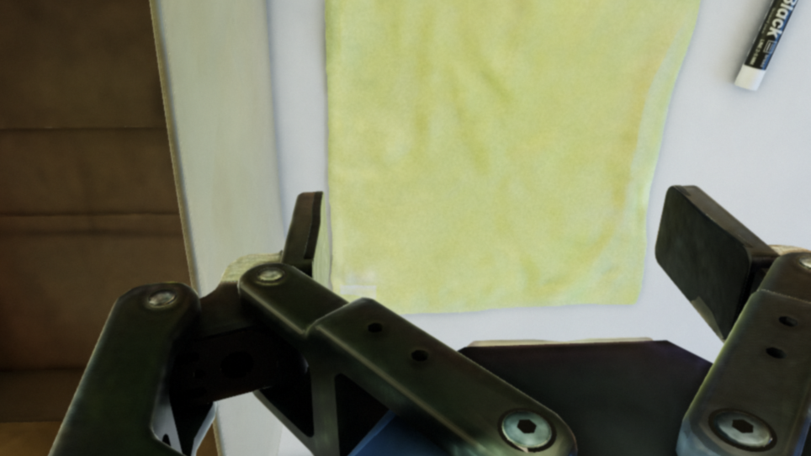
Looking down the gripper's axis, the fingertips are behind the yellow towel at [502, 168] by 38.1 cm.
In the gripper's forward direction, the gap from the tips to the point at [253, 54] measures 33.8 cm.
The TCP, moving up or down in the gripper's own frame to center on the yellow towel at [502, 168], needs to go 14.3 cm down.
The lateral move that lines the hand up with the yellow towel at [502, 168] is 8.7 cm to the right.
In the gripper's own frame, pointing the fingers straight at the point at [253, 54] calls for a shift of 12.4 cm to the left and 3.0 cm down.
